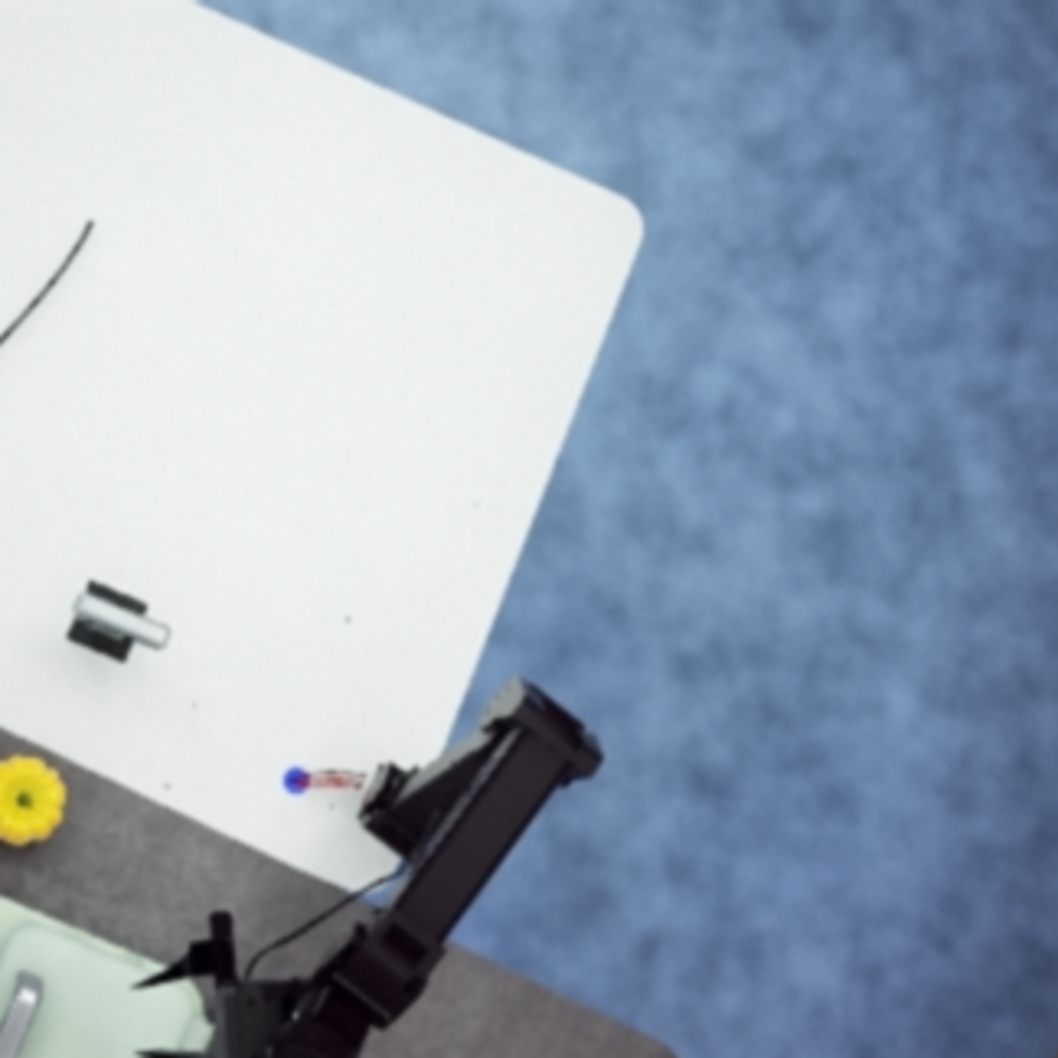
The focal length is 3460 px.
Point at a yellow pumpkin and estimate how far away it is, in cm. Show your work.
Location: (24, 817)
Opposite edges: (21, 757), (21, 845)
Size in pixels = 845 - 757 = 88 px
Real size ≈ 8.0 cm
Distance from the camera = focal length × real size / size in pixels = 3460 × 8.0 / 88 = 314.5 cm
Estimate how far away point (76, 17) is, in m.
3.242
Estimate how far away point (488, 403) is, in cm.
329.4
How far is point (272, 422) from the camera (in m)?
3.251
